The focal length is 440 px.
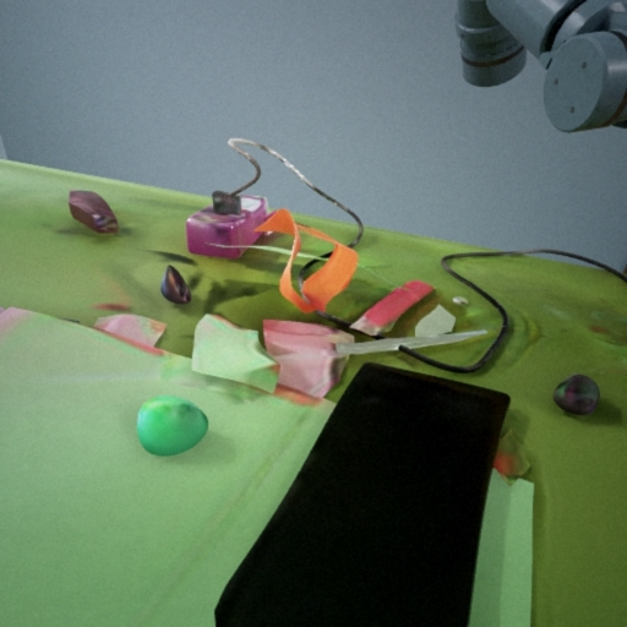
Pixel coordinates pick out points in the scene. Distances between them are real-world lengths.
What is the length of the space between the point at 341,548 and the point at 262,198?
0.392m

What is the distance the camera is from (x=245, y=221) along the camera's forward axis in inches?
16.96

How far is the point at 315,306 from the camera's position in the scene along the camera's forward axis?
0.905 ft

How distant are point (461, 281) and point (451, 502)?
0.830 ft

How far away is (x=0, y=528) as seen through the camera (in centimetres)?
15.6

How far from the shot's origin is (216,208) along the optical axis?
17.05 inches

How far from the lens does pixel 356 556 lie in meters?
0.159

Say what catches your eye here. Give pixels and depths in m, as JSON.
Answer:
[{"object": "purple power strip", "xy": [236, 218], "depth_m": 0.420}, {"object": "glue stick", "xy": [412, 344], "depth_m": 0.300}, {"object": "pale flat scrap", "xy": [432, 321], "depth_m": 0.332}, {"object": "teal-green egg-shaped ball", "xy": [181, 428], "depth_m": 0.194}, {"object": "pink paper scrap", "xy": [319, 372], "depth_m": 0.270}, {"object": "glue gun cable", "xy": [486, 295], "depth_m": 0.368}]

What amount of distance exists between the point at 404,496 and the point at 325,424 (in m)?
0.054

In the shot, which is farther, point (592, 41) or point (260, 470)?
point (592, 41)

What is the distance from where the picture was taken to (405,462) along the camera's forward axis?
0.200 metres

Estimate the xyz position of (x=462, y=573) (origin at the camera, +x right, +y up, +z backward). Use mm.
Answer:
(53, -93, -156)

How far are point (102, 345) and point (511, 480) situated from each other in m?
0.239

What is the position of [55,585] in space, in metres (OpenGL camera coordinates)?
(-0.083, -0.088, -0.141)

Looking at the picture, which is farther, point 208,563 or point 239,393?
point 239,393

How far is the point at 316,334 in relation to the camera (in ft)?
0.983

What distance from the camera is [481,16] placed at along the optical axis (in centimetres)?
46.6

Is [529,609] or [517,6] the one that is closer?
[529,609]
